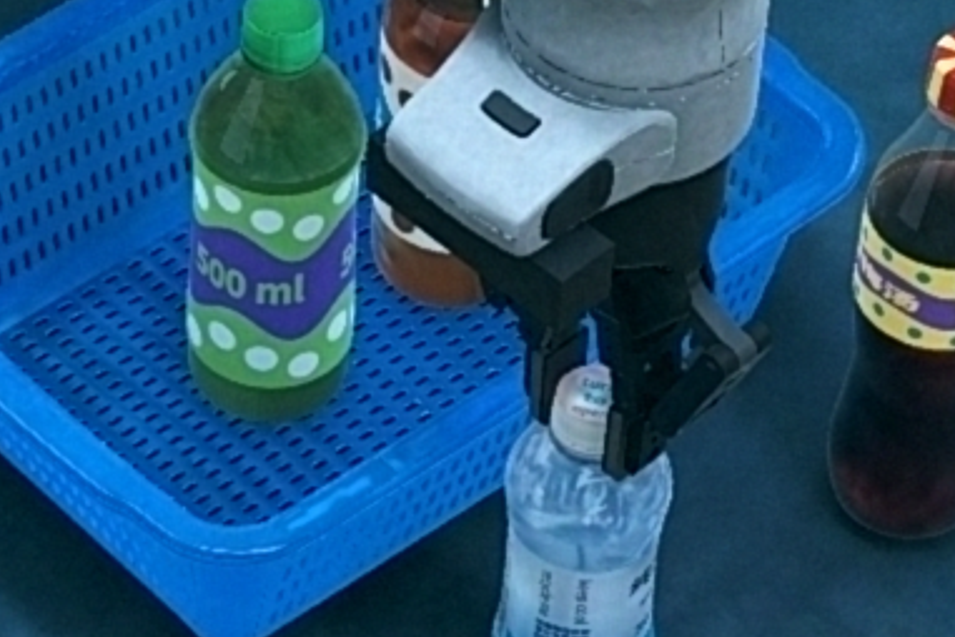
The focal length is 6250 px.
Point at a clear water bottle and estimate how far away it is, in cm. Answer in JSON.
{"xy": [582, 610], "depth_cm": 226.8}
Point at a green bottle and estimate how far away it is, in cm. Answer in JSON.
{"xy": [264, 194], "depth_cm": 233.9}
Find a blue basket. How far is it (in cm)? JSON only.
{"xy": [13, 415], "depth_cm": 231.9}
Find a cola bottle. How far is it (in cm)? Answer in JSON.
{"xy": [926, 342], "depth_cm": 233.7}
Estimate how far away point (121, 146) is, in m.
2.485
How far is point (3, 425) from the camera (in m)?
2.400
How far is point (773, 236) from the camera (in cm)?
239.0
